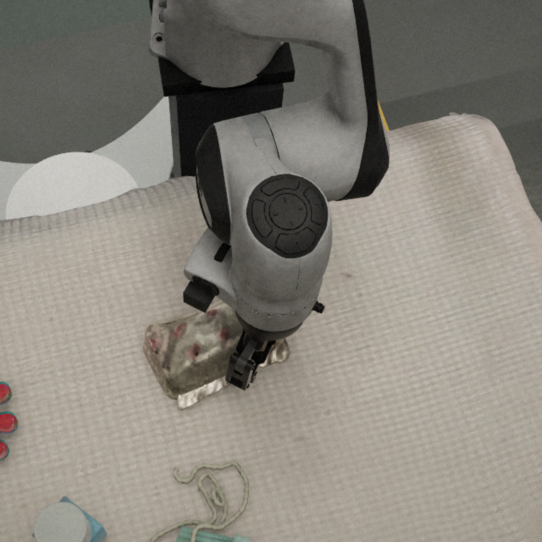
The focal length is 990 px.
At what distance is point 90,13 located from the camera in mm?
2170

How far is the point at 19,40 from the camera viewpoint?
213.1 cm

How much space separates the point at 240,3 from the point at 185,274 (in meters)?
0.33

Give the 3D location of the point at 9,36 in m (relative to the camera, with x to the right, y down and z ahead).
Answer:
(-0.562, -0.504, 2.133)

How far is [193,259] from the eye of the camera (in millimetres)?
967

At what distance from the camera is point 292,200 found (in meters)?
0.83

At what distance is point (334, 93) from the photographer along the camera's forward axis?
0.87 meters

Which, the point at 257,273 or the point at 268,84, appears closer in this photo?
the point at 257,273

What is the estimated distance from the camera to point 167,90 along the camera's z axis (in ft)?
4.14

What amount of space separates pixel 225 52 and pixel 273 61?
3.39 inches

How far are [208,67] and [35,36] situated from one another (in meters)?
1.03

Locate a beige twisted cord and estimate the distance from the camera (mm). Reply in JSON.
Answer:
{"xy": [207, 526], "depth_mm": 1038}

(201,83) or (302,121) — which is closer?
(302,121)

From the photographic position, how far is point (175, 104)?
4.301ft

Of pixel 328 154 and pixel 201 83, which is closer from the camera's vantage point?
pixel 328 154

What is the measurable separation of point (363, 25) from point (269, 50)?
489 millimetres

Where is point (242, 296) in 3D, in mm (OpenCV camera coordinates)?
(-26, 24, 924)

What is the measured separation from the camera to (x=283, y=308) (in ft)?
3.00
